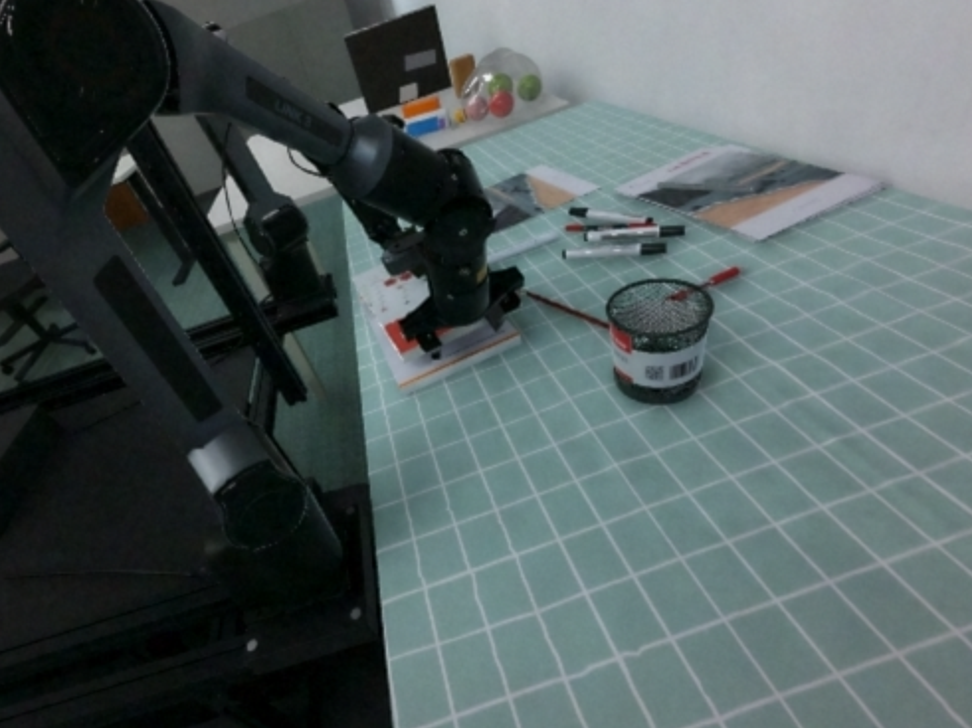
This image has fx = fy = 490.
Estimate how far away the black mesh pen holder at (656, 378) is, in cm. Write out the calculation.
Real size ≈ 12.8 cm
Edge pixels: (660, 279), (660, 405)
Size in the image = 405 − 279 = 126 px
Distance from the camera = focal length × real size ÷ size in the image = 490 × 12.8 ÷ 126 = 49.8 cm
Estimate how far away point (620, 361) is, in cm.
48.8
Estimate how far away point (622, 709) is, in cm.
31.8
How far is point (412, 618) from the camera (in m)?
0.400
